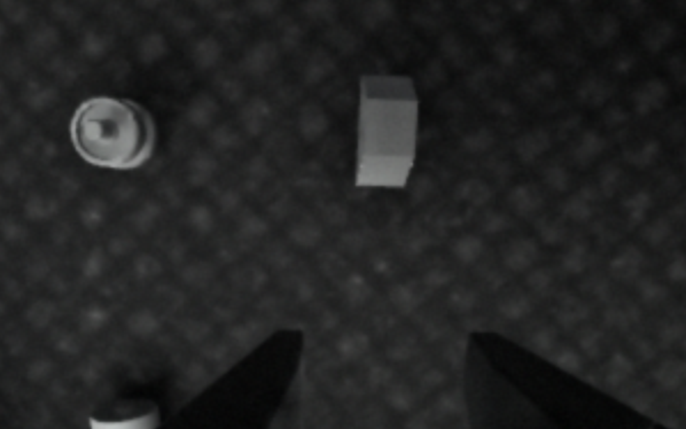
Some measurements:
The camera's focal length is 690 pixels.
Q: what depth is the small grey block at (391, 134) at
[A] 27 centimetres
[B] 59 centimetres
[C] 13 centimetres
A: C
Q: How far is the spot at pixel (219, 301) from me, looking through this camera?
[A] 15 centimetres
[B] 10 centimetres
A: A
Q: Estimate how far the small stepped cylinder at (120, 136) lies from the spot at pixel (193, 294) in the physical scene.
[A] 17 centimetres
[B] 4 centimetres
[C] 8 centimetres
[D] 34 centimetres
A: B
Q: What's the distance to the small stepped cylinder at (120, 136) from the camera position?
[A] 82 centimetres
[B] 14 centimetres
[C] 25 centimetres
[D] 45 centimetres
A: B
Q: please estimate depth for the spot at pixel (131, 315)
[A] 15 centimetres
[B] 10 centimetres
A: A
